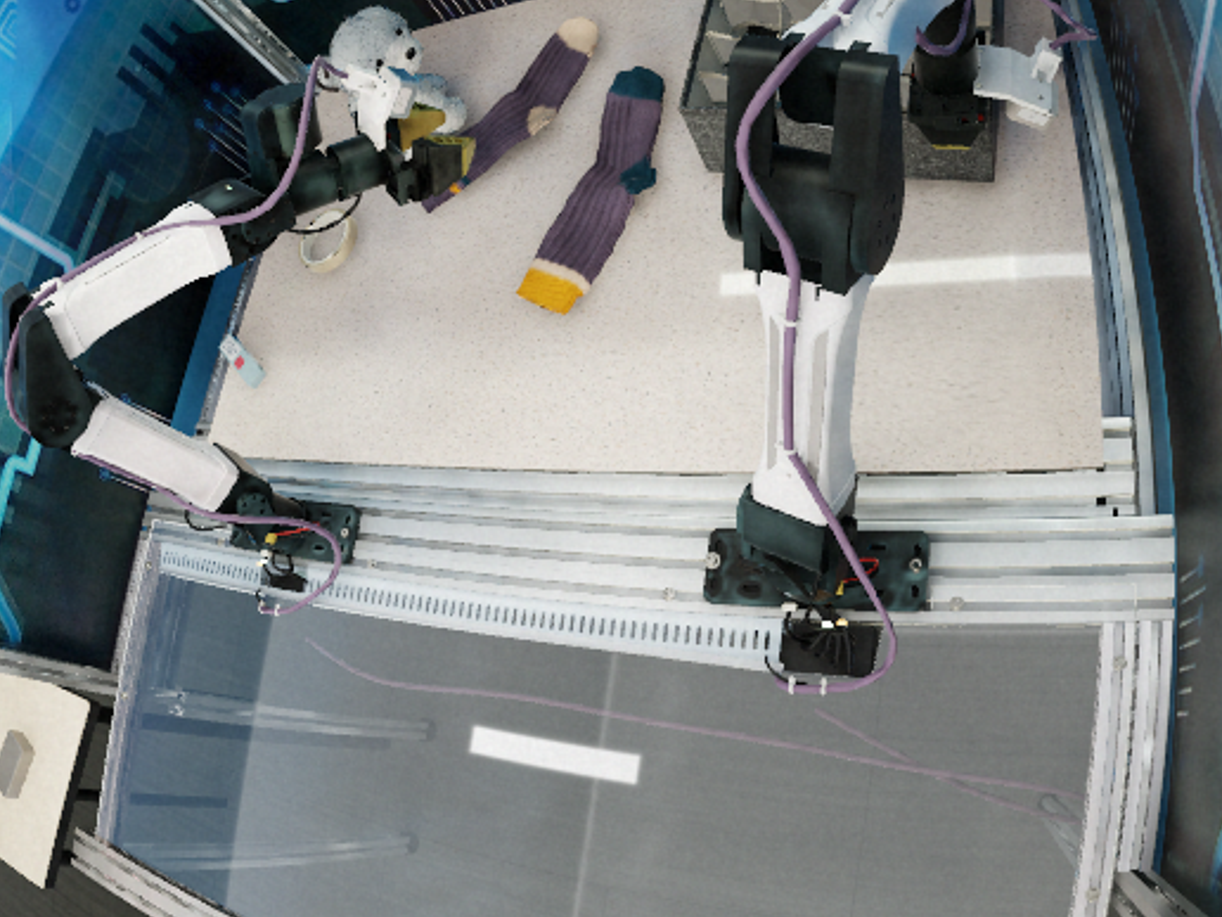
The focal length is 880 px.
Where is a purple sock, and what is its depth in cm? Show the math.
Pixel: (552, 69)
Edges: (425, 210), (599, 28)
Apparent size = √((599 - 425)² + (210 - 28)²) = 252 px
Actual size ≈ 33.1 cm
Depth = focal length · actual size / apparent size = 880 · 33.1 / 252 = 115.6 cm
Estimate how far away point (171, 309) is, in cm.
120.7
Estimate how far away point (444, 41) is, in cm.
126.5
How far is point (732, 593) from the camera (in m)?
0.74
